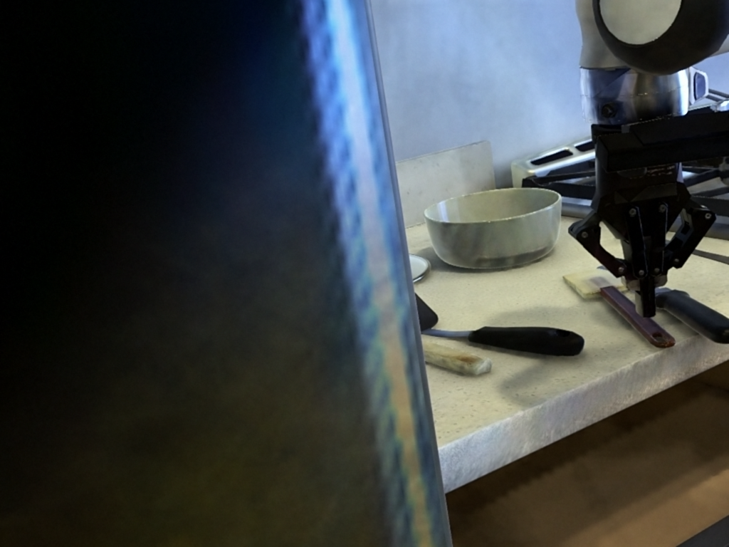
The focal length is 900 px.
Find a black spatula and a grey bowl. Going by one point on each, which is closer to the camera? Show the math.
Black spatula: at (559, 341), depth ≈ 80.7 cm
Grey bowl: at (489, 233), depth ≈ 109.0 cm
Compare the depths: 80.7 < 109.0
Closer to the camera: black spatula
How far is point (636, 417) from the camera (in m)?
1.09
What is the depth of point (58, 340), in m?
0.31
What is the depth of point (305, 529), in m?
0.38
